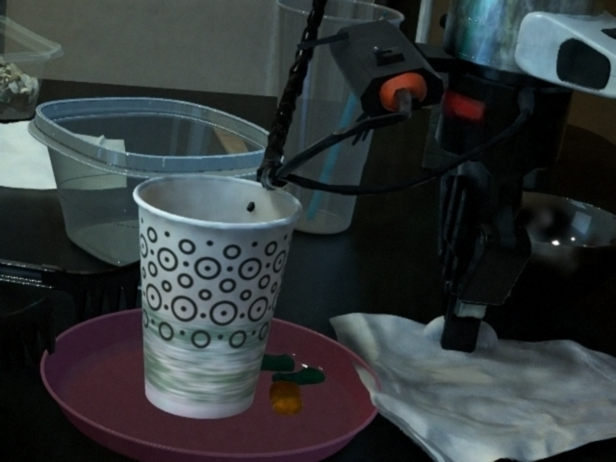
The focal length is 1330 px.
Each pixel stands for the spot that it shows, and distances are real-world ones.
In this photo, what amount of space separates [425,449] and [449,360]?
0.123 meters

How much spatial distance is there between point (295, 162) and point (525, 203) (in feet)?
1.328

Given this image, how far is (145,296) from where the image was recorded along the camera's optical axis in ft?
2.290

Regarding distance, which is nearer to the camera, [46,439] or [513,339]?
[46,439]

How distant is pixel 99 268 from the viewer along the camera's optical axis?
91.3 centimetres

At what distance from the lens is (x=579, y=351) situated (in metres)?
0.844

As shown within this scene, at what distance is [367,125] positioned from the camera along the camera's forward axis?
62.0 centimetres

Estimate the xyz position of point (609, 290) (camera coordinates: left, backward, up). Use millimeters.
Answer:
(-226, -999, -44)

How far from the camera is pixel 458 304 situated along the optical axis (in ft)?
2.656

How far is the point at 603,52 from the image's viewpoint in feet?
2.328

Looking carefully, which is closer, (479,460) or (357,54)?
(479,460)

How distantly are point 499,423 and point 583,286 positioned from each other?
0.662ft

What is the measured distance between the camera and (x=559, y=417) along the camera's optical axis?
2.466 feet

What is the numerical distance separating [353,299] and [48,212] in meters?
0.255

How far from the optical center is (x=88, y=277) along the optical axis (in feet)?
2.680

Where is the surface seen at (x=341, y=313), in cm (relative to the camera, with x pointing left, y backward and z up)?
(-2.2, -88.8, -5.5)

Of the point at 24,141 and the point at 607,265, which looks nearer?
the point at 607,265
